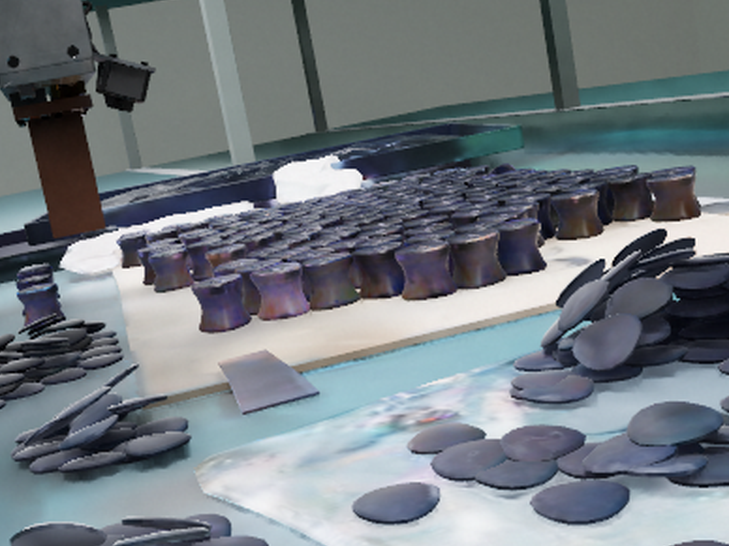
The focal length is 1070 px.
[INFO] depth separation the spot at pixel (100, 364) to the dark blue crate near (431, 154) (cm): 45.6
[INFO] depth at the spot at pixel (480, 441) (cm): 25.9
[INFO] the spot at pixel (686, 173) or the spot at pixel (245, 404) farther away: spot at pixel (686, 173)
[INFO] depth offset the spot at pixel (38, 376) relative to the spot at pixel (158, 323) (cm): -7.3
